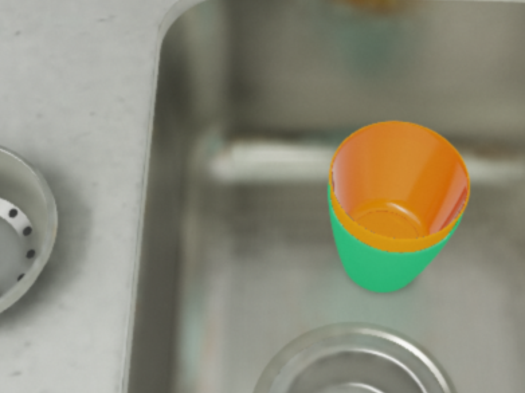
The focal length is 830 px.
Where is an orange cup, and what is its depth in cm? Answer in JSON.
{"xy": [404, 161], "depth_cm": 49.4}
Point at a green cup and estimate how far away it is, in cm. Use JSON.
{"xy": [369, 259], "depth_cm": 46.1}
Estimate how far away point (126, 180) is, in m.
0.364
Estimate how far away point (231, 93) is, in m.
0.522
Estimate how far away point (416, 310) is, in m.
0.517
